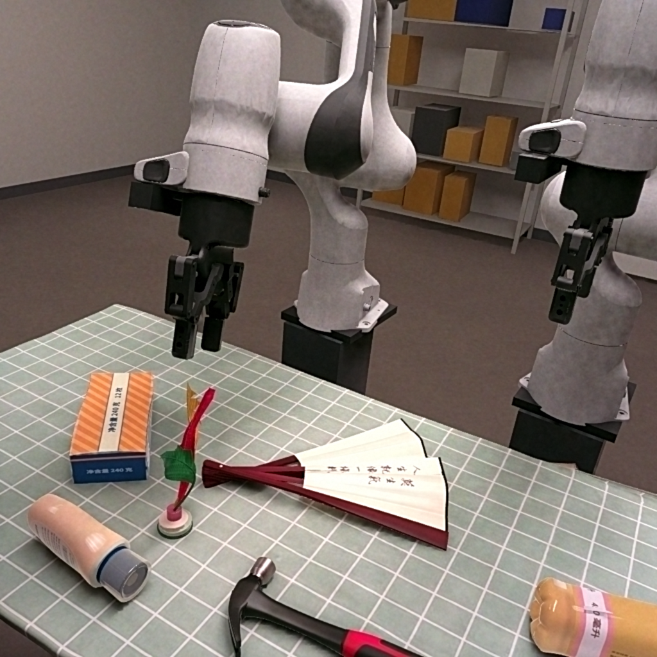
camera depth of the point at (548, 436) (millimetres) ... 1041
the colourful feather shuttlecock seen at (182, 525) depth from viewpoint (millimetres) ... 728
measured distance the point at (260, 574) to the colourful feather shuttlecock seen at (182, 525) (millimetres) ... 119
line length the point at (253, 386) to the squeeze bottle seen at (55, 520) (millimetres) ... 438
spatial distance the point at (296, 118) to the folding fan seen at (389, 486) (millimetres) ... 474
the folding fan seen at (389, 486) observed depth (millimetres) ... 816
more remote of the point at (253, 386) and the point at (296, 118) ... point at (253, 386)
